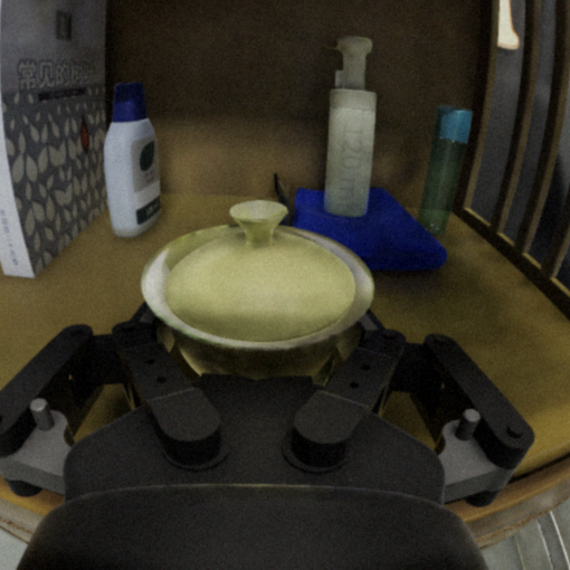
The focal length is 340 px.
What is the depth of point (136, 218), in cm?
28.3
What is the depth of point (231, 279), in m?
0.109
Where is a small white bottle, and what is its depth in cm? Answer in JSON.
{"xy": [130, 207], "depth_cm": 27.4}
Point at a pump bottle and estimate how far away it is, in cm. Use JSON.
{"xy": [345, 165], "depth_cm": 30.6}
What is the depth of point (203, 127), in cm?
36.6
